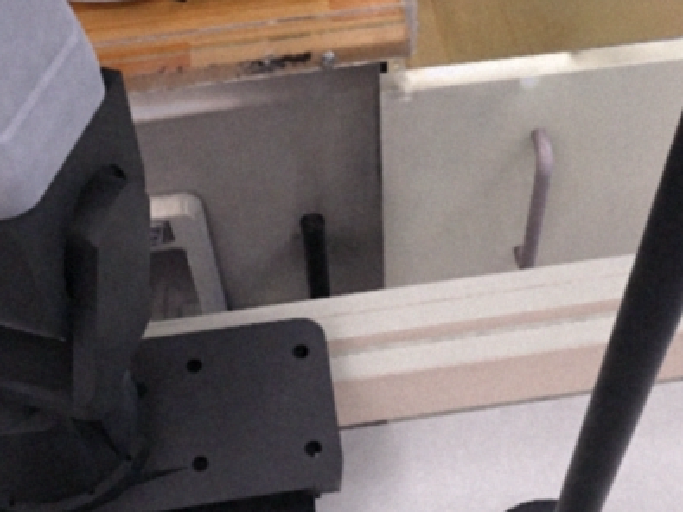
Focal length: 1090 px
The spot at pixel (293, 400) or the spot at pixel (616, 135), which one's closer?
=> spot at pixel (293, 400)
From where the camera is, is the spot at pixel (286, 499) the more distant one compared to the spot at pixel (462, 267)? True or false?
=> false
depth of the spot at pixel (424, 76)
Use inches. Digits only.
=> 24.1
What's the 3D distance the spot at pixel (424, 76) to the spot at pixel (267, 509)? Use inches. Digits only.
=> 12.0
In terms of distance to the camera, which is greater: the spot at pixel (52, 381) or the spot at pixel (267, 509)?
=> spot at pixel (267, 509)
